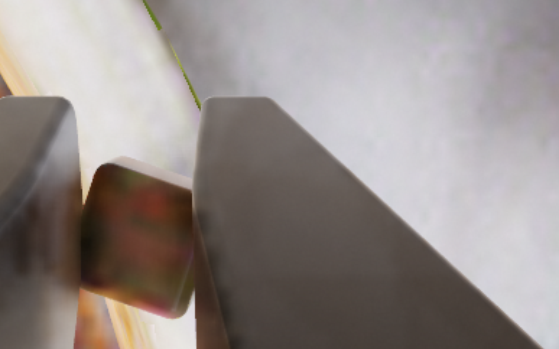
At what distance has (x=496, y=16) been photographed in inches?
6.16

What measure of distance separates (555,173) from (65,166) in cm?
10.6

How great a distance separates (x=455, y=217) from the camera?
0.160 metres

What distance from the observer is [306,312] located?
0.042 meters

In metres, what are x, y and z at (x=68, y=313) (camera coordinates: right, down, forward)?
(-0.012, 0.008, 0.067)

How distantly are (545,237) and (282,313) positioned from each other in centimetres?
12.4

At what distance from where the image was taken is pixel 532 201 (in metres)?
0.160

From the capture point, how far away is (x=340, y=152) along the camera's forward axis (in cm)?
15.9

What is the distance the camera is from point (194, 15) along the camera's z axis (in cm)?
15.7

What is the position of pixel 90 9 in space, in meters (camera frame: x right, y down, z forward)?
(-0.014, -0.012, 0.089)

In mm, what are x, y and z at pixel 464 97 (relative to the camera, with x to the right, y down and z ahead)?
(24, -10, 158)

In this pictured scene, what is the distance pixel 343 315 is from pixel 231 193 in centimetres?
1.2

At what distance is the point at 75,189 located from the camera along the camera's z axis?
0.227ft

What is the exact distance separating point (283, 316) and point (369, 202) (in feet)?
0.038

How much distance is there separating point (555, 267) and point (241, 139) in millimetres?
109

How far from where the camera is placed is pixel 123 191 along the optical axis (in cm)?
7.1

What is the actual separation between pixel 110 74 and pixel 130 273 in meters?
0.023

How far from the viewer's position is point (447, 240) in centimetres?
16.1
